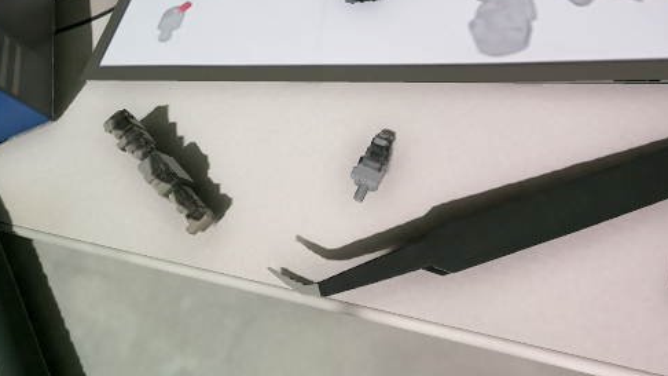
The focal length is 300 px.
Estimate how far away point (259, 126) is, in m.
0.092
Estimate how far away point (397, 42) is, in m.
0.091
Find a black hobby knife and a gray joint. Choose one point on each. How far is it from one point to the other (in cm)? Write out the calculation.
Black hobby knife: at (2, 318), depth ≈ 7.5 cm
Gray joint: at (363, 176), depth ≈ 7.2 cm
Offset across the image ≈ 9.6 cm
Depth offset = 7.5 − 7.2 = 0.3 cm
Total distance = √(offset across the image² + depth offset²) = √(9.6² + 0.3²) = 9.6 cm
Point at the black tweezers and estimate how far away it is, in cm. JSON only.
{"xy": [477, 230], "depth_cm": 6.2}
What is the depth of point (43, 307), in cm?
8.4
